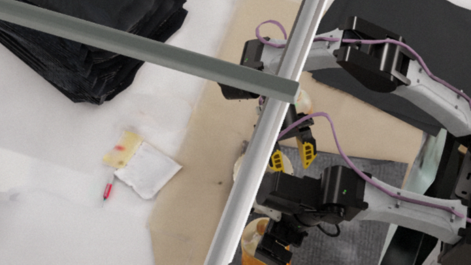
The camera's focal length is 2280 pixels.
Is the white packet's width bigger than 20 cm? No
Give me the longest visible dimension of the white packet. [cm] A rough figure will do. 13
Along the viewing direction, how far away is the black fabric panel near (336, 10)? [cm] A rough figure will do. 454
